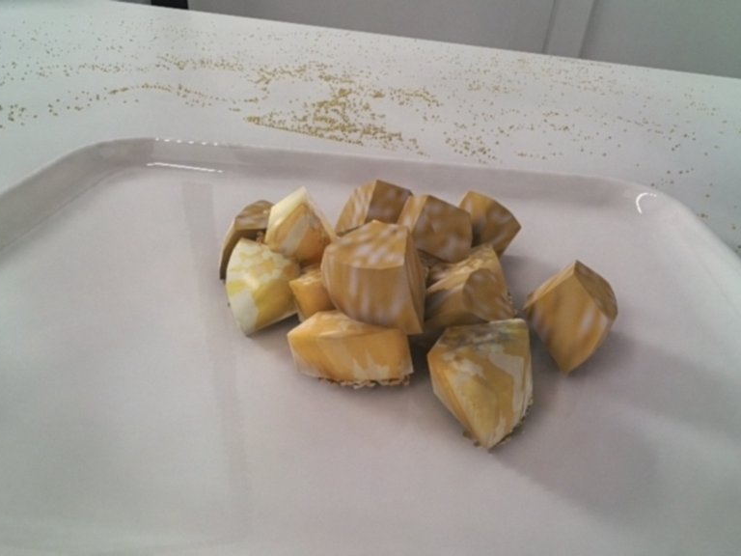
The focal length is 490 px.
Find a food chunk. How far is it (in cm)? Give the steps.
Location: (260, 271)
Edge pixels: (225, 284), (293, 290)
Span in the image = sqrt((293 - 225)^2 + (290 - 284)^2) = 68 px
Physical span: about 1.9 cm
Distance = focal length * physical span / span in the image = 490 * 1.9 / 68 = 13.7 cm
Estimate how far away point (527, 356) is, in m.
0.112
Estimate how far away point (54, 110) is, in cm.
30.0
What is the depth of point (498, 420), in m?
0.105
